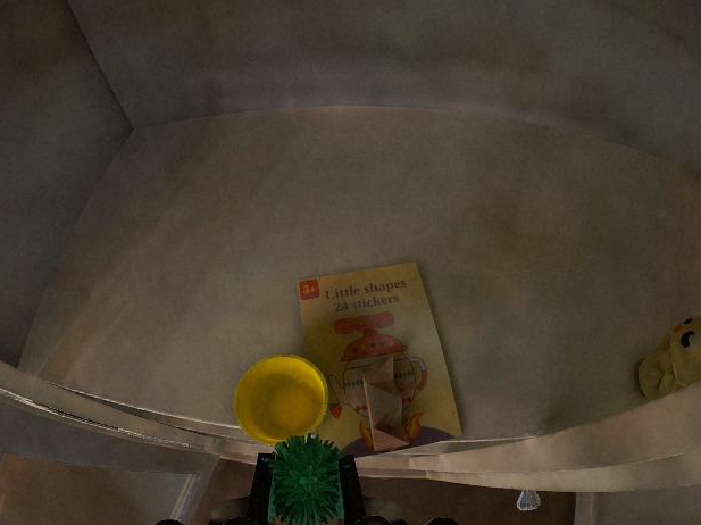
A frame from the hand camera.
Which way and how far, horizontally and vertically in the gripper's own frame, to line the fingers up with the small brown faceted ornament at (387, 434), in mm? right 53 mm, down 28 mm
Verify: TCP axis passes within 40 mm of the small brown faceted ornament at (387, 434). no
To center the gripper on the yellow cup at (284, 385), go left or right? left
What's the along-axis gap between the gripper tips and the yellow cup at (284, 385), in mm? 114 mm
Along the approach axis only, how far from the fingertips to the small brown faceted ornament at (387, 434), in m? 0.067 m
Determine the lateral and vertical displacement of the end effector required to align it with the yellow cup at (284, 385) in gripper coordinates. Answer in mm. left 14 mm, down 15 mm
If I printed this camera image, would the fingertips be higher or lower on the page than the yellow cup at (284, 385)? lower
